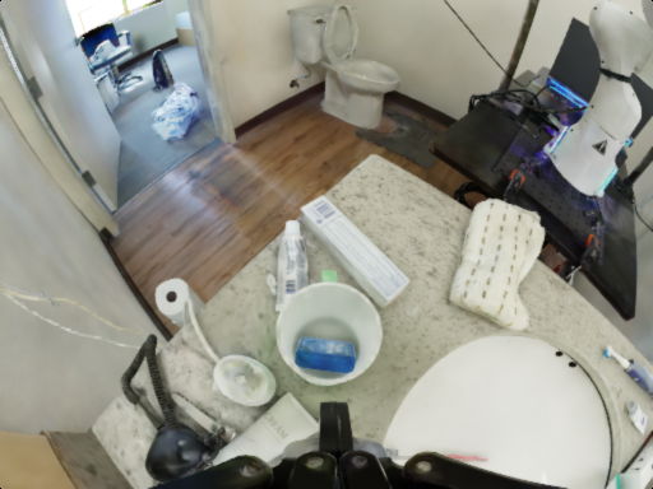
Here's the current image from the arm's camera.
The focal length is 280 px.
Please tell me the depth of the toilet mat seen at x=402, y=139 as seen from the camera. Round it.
1.79 m.
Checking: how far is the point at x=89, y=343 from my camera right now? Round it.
That's 0.38 m.
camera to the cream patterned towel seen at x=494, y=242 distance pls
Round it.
0.30 m.
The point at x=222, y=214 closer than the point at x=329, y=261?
Nope.
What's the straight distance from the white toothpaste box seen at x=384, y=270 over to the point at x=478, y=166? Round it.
roughly 0.38 m
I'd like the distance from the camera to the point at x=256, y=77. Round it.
The camera is 1.53 m from the point at x=256, y=77.
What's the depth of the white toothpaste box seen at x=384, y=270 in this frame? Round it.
0.28 m or so.
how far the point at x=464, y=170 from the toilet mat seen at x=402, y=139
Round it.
roughly 1.44 m
